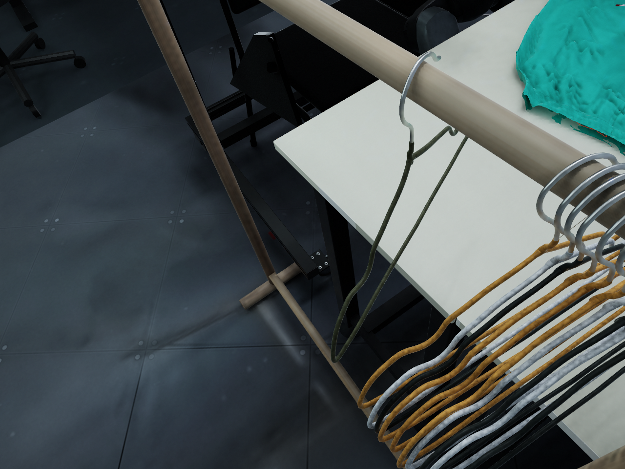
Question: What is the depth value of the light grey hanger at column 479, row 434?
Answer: 29.7 cm

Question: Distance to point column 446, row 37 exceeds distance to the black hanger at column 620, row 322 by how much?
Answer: 75.6 cm

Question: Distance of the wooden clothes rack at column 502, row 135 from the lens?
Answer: 25.9 cm

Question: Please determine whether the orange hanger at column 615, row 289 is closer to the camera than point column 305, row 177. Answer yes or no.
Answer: Yes

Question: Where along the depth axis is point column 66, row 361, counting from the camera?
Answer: 144.8 cm

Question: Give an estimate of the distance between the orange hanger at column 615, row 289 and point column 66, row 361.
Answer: 153.4 cm

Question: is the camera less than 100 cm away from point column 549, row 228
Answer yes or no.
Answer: Yes

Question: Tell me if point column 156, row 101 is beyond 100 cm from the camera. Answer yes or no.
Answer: Yes

